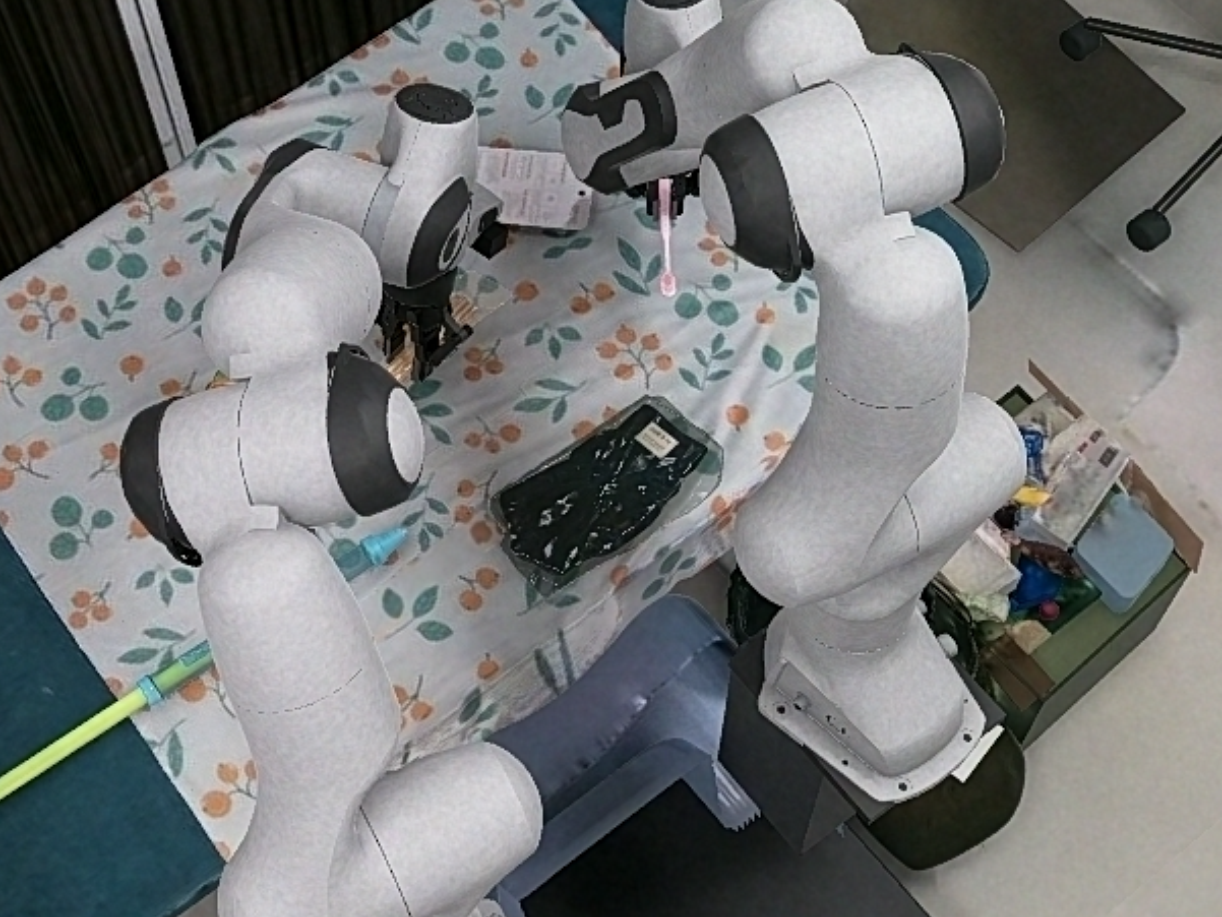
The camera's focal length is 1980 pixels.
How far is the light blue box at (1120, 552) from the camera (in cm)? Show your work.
Physical size ≈ 11.4 cm
Edges: (1094, 585), (1150, 516)
Size in pixels = √((1150 − 1094)² + (585 − 516)²) = 89 px
Depth = focal length × physical size ÷ size in pixels = 1980 × 11.4 ÷ 89 = 253.6 cm
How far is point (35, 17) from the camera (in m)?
2.423
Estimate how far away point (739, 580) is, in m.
2.433
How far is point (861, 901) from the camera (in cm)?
237.1
